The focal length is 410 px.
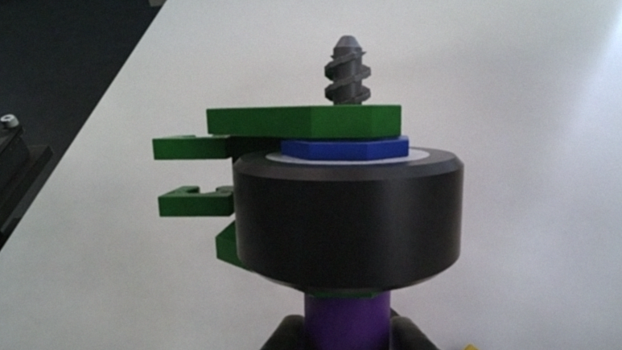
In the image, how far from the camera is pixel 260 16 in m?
0.585

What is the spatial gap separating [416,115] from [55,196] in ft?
0.896

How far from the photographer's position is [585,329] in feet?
0.580

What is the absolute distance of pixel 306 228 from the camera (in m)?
0.077

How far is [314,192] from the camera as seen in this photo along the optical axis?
0.248 feet

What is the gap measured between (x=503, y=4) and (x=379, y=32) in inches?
8.39

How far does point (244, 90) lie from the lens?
398mm

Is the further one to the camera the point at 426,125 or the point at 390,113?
the point at 426,125

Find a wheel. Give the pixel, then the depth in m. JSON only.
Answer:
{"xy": [289, 206], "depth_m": 0.078}

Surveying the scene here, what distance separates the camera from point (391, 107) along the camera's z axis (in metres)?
0.090

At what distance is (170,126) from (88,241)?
0.131 m

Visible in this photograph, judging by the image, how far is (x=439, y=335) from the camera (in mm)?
180

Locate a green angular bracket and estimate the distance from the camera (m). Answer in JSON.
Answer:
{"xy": [226, 141], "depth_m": 0.133}

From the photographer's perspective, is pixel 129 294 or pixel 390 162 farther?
pixel 129 294

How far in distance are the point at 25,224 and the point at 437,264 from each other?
27.2 cm

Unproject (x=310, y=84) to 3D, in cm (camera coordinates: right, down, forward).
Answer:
(0.0, -8.8, 40.1)

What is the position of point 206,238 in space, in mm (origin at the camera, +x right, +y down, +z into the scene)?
(-61, 37, 242)

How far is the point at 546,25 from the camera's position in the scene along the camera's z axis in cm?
49.8

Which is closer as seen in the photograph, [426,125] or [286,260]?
[286,260]
